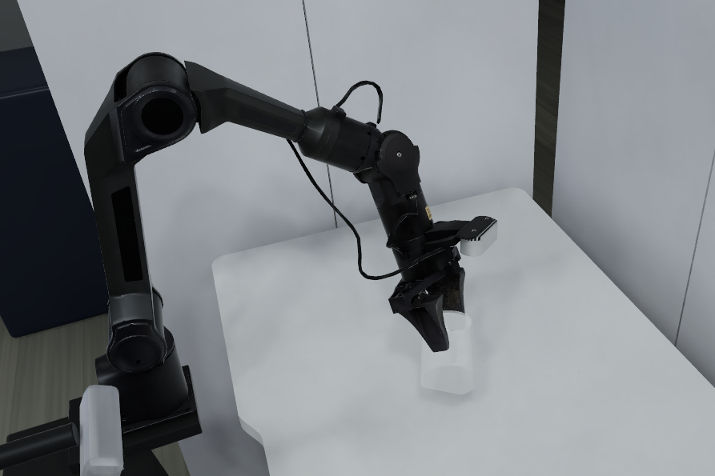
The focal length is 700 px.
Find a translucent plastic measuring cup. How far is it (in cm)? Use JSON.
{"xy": [436, 369], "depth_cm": 83.2}
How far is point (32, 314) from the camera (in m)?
2.19
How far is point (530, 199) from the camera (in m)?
1.33
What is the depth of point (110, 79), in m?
1.03
